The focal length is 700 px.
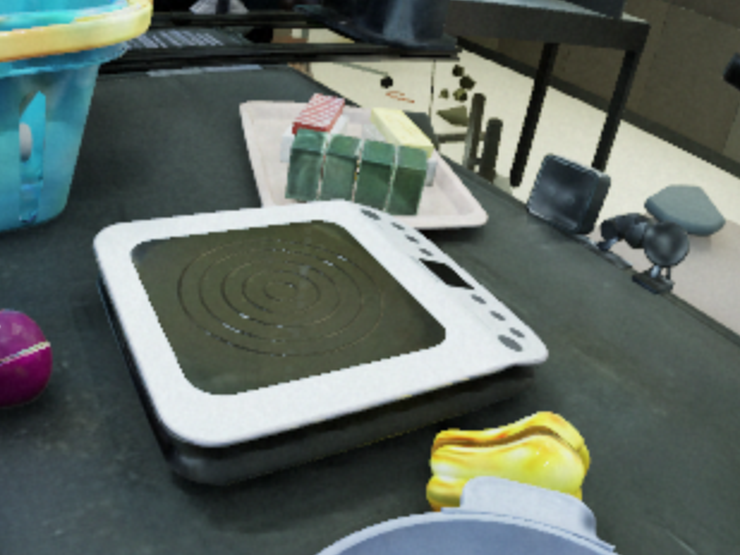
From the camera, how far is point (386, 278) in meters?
0.33

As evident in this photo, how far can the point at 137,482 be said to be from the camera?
9.50 inches

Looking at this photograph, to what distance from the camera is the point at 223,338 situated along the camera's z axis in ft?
0.88

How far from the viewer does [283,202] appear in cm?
44.8

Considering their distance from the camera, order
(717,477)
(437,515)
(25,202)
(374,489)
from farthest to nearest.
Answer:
(25,202), (717,477), (374,489), (437,515)

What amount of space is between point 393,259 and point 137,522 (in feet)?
0.58

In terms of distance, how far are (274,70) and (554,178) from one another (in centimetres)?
36.8

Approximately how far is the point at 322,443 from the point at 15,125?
22.1 cm

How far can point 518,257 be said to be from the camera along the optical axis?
0.44 metres

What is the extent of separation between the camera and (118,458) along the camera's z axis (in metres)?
0.25

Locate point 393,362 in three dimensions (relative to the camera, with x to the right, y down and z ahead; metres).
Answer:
(0.009, 0.033, 0.274)

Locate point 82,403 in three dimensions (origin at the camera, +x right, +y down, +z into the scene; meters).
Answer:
(-0.119, 0.052, 0.270)

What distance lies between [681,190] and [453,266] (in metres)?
0.93

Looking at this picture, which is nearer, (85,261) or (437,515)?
(437,515)

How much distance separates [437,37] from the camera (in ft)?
2.88

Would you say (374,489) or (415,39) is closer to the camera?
(374,489)

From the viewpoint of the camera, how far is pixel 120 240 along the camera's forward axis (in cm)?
31.8
